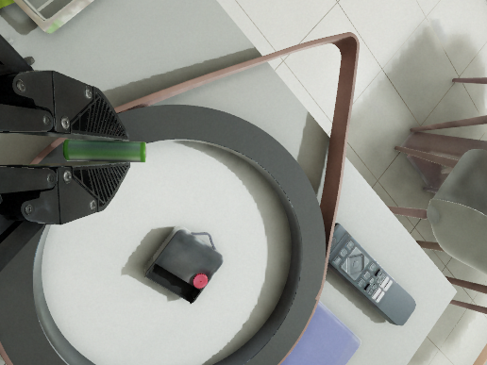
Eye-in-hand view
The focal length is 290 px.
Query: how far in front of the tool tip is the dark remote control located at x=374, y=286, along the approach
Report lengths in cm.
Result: 17.1 cm
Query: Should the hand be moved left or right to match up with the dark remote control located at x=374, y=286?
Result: Right
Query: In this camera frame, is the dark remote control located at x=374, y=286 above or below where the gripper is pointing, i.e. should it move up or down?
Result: Down
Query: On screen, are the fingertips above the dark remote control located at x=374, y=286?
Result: Yes
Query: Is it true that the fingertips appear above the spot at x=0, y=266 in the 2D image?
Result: Yes
